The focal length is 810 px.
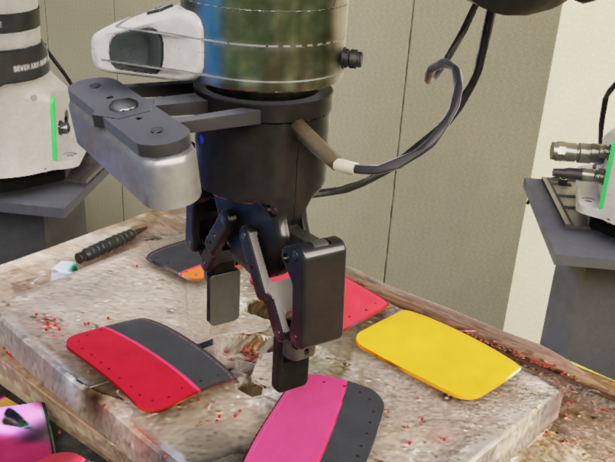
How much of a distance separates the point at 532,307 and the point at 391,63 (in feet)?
1.891

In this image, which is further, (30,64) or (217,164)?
(30,64)

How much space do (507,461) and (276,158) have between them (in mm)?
279

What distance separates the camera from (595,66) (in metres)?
1.425

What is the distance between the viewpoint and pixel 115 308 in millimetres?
654

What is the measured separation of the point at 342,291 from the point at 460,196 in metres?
1.276

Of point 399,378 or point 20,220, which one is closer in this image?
point 399,378

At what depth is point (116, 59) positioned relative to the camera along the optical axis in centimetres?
41.9

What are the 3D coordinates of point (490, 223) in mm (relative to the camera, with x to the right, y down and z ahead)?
(372, -15, 1645)

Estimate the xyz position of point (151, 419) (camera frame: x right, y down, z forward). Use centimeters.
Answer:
(-10.2, 12.4, 52.7)

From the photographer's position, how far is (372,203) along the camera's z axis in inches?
71.30

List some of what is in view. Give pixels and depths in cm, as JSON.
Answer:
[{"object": "flat leather panel", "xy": [297, 444], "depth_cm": 50.0}, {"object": "yellow leather panel", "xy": [461, 372], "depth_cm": 58.5}, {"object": "black handled awl punch", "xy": [87, 254], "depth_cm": 77.8}]

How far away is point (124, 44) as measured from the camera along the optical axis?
1.361ft

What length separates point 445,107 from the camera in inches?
64.07

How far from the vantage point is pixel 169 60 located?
1.346ft

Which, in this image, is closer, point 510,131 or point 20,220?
point 20,220

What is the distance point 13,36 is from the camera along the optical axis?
869 millimetres

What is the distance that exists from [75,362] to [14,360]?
0.075m
